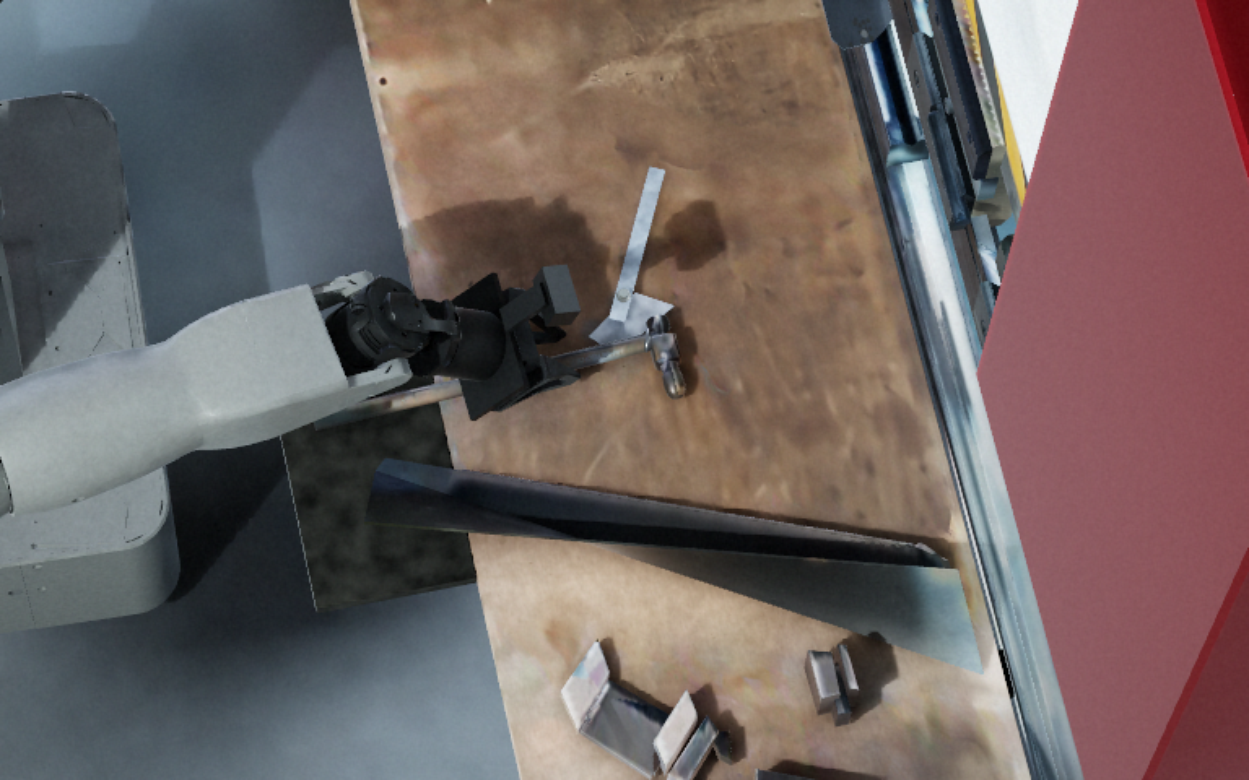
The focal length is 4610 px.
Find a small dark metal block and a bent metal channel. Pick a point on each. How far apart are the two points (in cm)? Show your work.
Small dark metal block: at (841, 689), depth ≈ 367.3 cm
Bent metal channel: at (675, 538), depth ≈ 374.5 cm
Offset in the image plane ≈ 17.7 cm
Depth offset = 374.5 - 367.3 = 7.2 cm
Distance = √(offset in the image plane² + depth offset²) = √(17.7² + 7.2²) = 19.1 cm
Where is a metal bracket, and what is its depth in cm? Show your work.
Pixel: (610, 725)
Opposite edges: (572, 675), (705, 757)
Size in pixels = √((705 - 572)² + (757 - 675)²) = 156 px
Actual size ≈ 12.7 cm
Distance = focal length · actual size / size in pixels = 4610 · 12.7 / 156 = 375.3 cm
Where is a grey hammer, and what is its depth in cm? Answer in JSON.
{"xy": [615, 350], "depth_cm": 379.4}
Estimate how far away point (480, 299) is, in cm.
372.6
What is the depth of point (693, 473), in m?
3.775
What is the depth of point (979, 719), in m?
3.703
